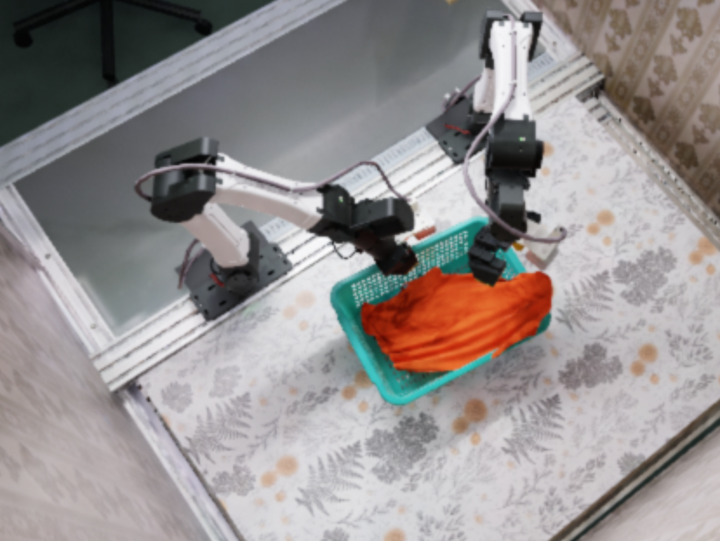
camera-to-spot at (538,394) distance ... 4.9 ft
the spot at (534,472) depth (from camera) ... 4.7 ft
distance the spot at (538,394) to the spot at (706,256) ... 1.6 ft
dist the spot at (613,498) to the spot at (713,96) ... 2.6 ft
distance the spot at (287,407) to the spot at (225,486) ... 0.6 ft
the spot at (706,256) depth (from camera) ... 5.2 ft
